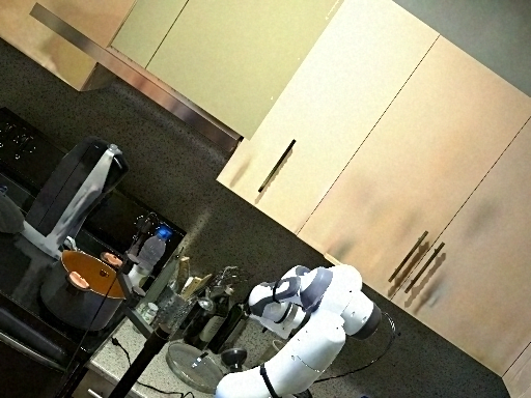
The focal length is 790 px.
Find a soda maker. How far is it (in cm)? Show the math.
Pixel: (60, 205)
Edge pixels: (39, 248), (109, 143)
Size in the image = sqrt((109 - 39)**2 + (248 - 143)**2) = 126 px
Real size ~ 42.7 cm
Depth = focal length * real size / size in the image = 790 * 42.7 / 126 = 267.7 cm
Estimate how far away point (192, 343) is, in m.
2.781
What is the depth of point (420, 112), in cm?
240.8
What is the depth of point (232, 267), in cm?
270.8
